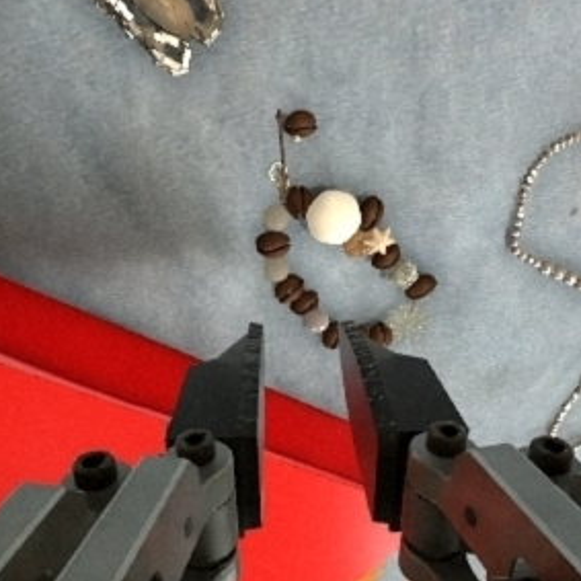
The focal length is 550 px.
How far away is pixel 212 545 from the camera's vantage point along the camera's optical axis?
7.4 cm

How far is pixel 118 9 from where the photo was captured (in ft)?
0.490

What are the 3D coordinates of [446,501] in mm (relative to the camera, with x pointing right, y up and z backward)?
(20, -28, -68)

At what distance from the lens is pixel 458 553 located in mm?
76

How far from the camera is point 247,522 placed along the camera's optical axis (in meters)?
0.085

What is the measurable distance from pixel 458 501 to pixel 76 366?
133mm

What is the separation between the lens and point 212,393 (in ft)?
0.308

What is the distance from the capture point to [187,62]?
158 millimetres

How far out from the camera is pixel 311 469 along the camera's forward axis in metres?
0.192

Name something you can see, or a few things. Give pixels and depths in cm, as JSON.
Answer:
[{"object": "brown beaded bracelet", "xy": [331, 210], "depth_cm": 17.7}, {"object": "silver metal jewelry", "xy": [155, 7], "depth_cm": 14.9}]

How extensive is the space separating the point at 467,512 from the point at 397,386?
0.033 m

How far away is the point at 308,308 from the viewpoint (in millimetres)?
204

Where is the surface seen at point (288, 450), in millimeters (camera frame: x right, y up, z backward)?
(-1, -59, -193)

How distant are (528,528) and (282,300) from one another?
153 mm

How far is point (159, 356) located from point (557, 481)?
0.491 feet
